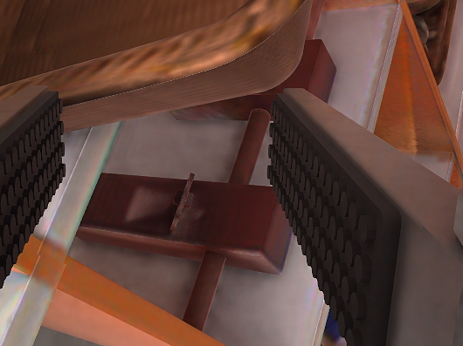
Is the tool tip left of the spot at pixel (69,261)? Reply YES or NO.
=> NO
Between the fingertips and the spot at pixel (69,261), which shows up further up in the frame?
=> The fingertips are further up in the frame.
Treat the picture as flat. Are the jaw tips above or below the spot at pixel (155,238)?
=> The jaw tips appear above the spot at pixel (155,238) in the picture.
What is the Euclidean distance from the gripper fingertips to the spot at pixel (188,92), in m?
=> The distance separating the spot at pixel (188,92) from the fingertips is 0.08 metres.
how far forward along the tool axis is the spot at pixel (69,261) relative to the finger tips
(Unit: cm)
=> For the fingertips to be even with the spot at pixel (69,261), the arm must advance 11 centimetres.
